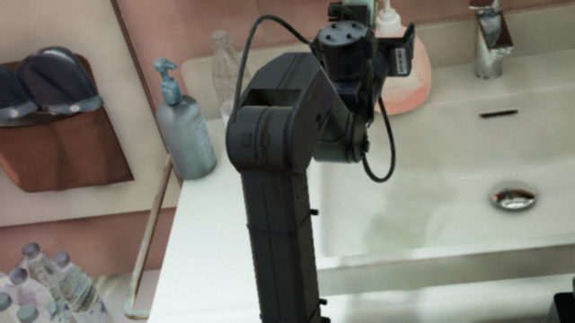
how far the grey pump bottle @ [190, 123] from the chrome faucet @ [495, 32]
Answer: 48.0 cm
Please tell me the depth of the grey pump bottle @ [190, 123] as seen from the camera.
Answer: 107.2 cm
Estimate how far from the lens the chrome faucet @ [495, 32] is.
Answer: 98.2 cm
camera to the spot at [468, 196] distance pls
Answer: 105.6 cm
